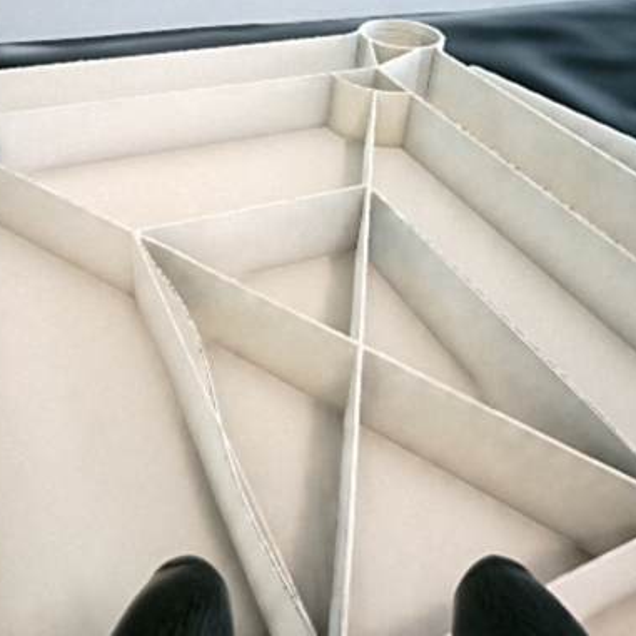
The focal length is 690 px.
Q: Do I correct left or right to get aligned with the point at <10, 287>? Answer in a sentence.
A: With the gripper as reference, the point at <10, 287> sits to the left.
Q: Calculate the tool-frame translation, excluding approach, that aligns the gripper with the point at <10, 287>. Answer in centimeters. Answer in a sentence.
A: In the gripper's own frame, pointing the fingers straight at the point at <10, 287> calls for a shift of 12.7cm to the left and 5.9cm down.
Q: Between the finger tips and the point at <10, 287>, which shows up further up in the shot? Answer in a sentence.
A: In the shot, the point at <10, 287> appears further up.
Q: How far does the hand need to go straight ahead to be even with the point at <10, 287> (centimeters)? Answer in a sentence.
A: The forward distance from the fingertips along the approach axis to the point at <10, 287> is 18.3cm.
